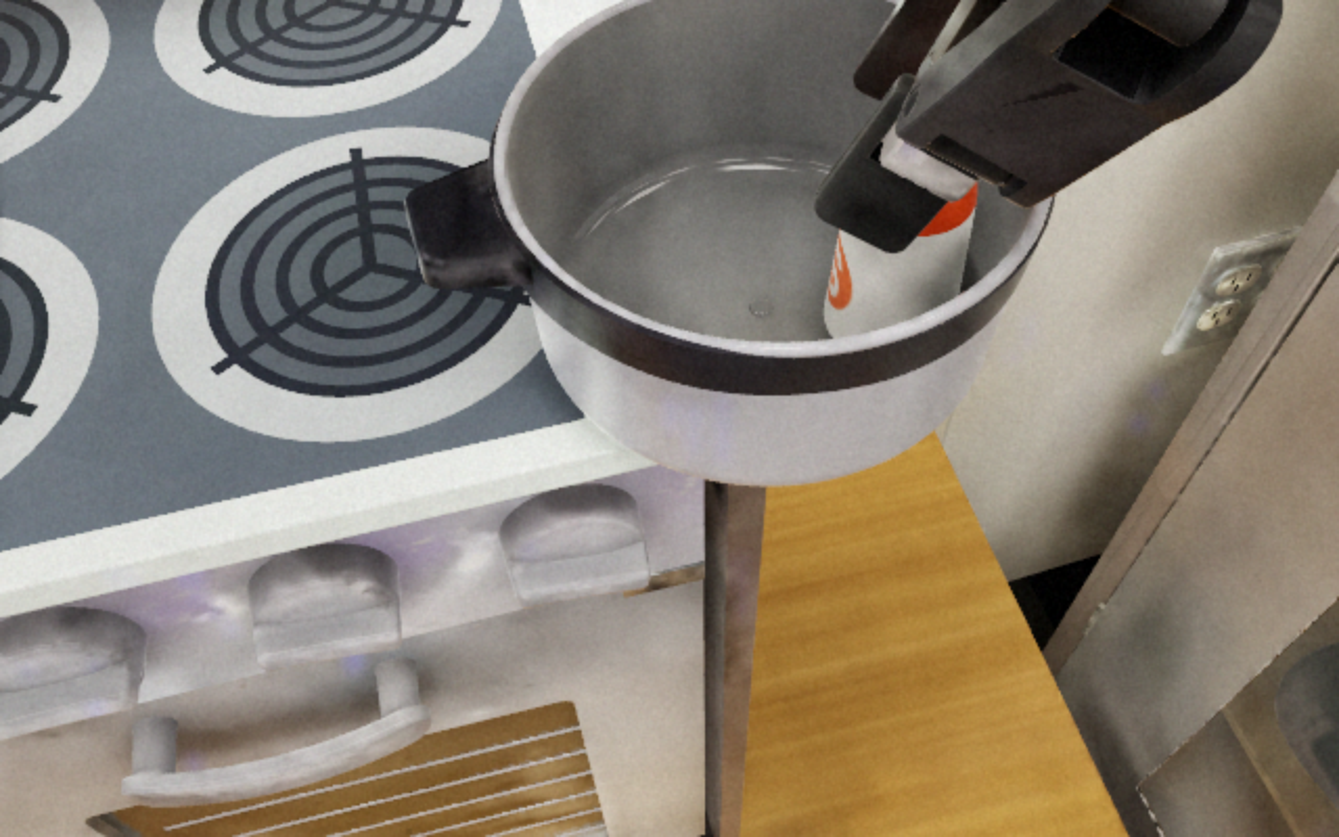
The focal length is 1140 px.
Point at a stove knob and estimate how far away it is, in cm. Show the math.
Position in the image: (561, 551)
Edges: (502, 554), (644, 531)
Apparent size = √((644 - 502)² + (554 - 531)²) = 144 px
Actual size ≈ 4.1 cm
Distance from the camera = focal length × actual size / apparent size = 1140 × 4.1 / 144 = 32.5 cm
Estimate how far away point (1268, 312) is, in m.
0.623
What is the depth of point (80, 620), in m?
0.303
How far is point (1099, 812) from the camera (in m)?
0.742
